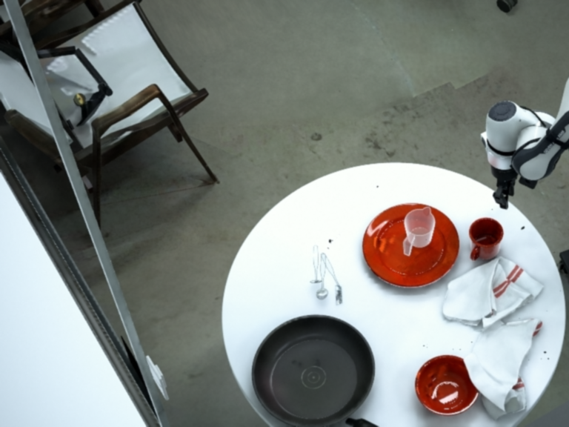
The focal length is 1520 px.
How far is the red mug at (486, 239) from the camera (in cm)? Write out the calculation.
Real span ≈ 11.4 cm
Edges: (485, 217), (487, 259)
Span in the image = √((487 − 485)² + (259 − 217)²) = 42 px
Distance from the camera = focal length × real span / span in the image = 1520 × 11.4 / 42 = 412.6 cm
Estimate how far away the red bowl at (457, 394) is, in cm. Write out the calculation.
Real span ≈ 16.4 cm
Edges: (431, 358), (458, 414)
Span in the image = √((458 − 431)² + (414 − 358)²) = 62 px
Distance from the camera = focal length × real span / span in the image = 1520 × 16.4 / 62 = 402.1 cm
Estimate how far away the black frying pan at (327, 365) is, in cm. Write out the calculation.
Real span ≈ 31.4 cm
Edges: (251, 370), (374, 370)
Span in the image = 374 − 251 = 123 px
Distance from the camera = focal length × real span / span in the image = 1520 × 31.4 / 123 = 388.0 cm
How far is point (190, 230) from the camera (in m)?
5.013
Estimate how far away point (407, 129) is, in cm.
519.9
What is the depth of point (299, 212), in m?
4.183
